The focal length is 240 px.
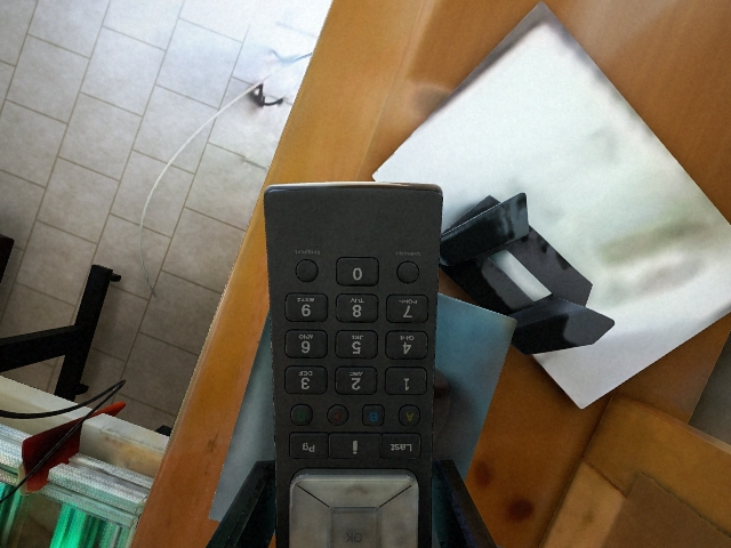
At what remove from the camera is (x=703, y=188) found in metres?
0.24

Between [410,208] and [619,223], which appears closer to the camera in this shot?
[410,208]

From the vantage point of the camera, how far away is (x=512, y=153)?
0.22m

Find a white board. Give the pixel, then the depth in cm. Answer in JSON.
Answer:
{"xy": [571, 152], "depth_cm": 22.3}

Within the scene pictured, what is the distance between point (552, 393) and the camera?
24.7 cm

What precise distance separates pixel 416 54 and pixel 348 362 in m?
0.30

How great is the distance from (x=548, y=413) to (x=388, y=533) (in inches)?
10.53

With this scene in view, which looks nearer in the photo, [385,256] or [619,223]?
[385,256]

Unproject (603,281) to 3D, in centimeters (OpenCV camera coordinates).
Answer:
(22.1, 0.7, 22.6)

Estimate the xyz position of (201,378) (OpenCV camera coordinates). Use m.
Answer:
(-0.170, 0.109, 0.253)

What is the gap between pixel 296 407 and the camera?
0.210 ft

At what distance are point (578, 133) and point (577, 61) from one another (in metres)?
0.06

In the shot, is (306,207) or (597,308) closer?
(306,207)

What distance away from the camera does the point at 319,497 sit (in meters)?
0.06

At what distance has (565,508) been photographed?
9.51 inches

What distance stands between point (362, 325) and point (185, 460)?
1.068ft

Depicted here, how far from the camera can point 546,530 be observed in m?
0.25

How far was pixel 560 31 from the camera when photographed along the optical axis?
220 mm

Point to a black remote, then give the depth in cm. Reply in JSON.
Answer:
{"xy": [366, 309], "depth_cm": 6.3}
